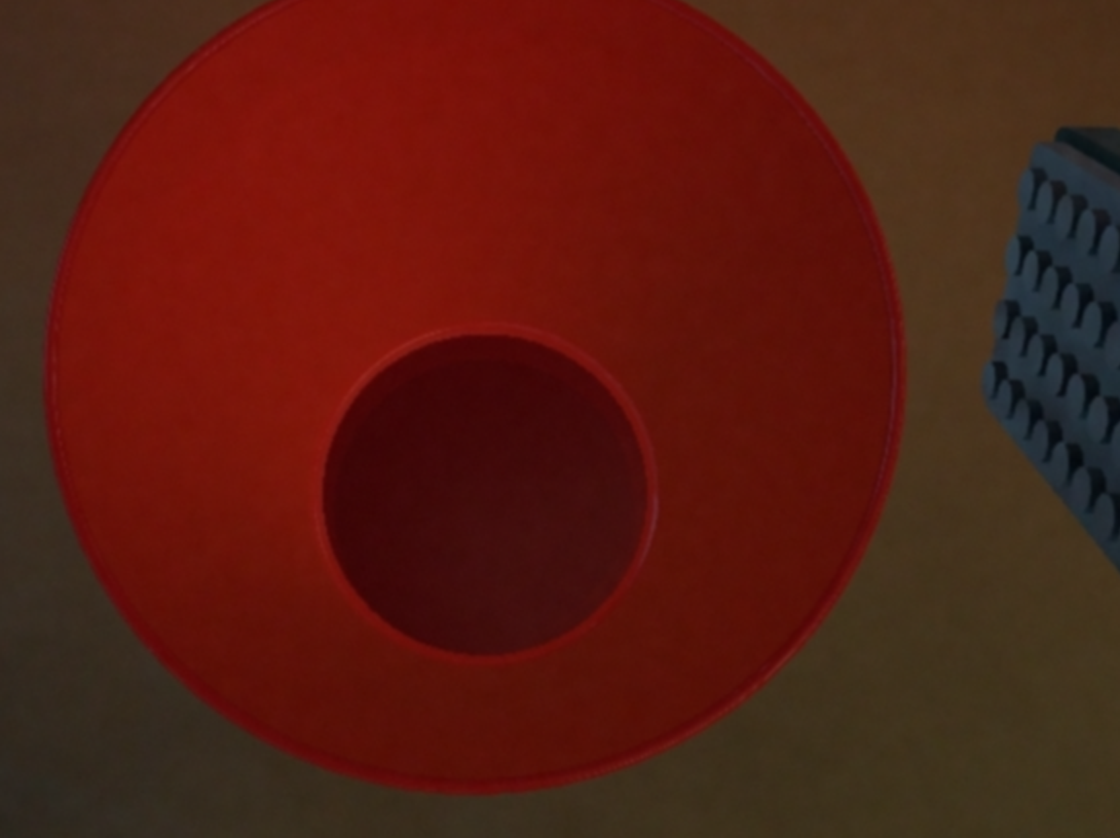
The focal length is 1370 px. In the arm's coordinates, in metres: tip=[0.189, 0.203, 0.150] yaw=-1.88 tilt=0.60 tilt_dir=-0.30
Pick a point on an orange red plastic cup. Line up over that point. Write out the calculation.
Orange red plastic cup: at (467, 428)
Spot straight below the gripper: (489, 418)
Offset right in the image ≈ -0.004 m
Offset up in the image ≈ -0.001 m
Image right, in the arm's axes = (cos(yaw), sin(yaw)) = (cos(-1.88), sin(-1.88)) = (-0.304, -0.953)
Image up, in the arm's axes = (-sin(yaw), cos(yaw)) = (0.953, -0.304)
Move = offset right · image right + offset up · image up = -0.004 · (-0.304, -0.953) + (-0.001) · (0.953, -0.304) = (0.000, 0.004) m
Goal = tip + move = (0.189, 0.203) + (0.000, 0.004) = (0.189, 0.207) m
Length of the move = √(0.000² + 0.004²) = 0.004 m
Lined up before the move (within 0.02 m)? 0.004 < 0.02, so yes
